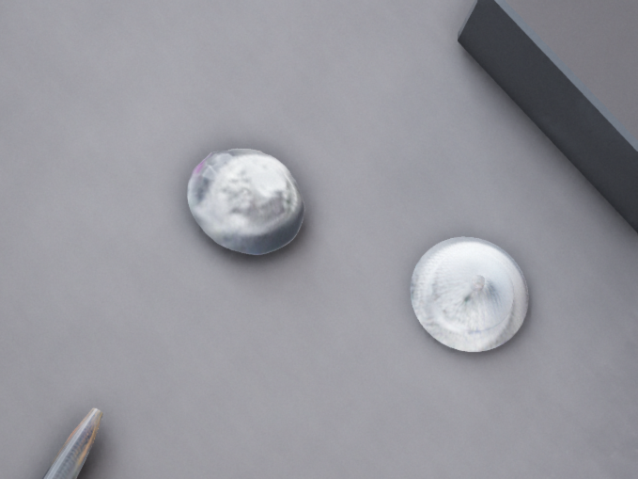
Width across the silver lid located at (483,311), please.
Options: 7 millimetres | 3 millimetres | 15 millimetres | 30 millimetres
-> 30 millimetres
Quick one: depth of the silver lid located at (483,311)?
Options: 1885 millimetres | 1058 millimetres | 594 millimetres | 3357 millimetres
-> 594 millimetres
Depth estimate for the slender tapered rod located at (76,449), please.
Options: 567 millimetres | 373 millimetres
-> 567 millimetres
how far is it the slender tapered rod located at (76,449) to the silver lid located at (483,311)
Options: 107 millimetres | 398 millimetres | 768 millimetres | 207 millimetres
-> 107 millimetres
